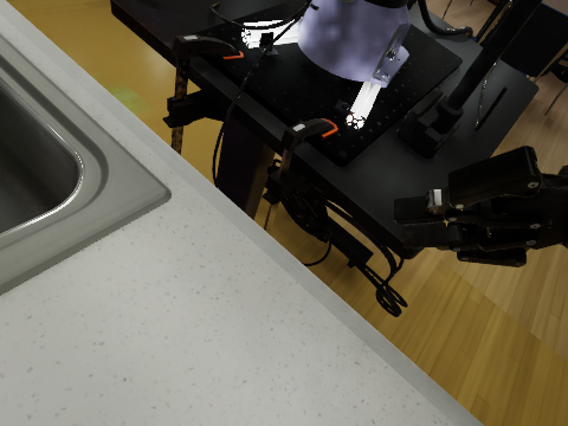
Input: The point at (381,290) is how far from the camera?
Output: 59.9 centimeters
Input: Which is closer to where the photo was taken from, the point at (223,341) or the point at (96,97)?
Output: the point at (223,341)
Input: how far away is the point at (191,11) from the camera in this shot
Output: 63.0 centimeters
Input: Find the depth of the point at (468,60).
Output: 78.6 centimeters
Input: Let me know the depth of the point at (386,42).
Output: 53.3 centimeters
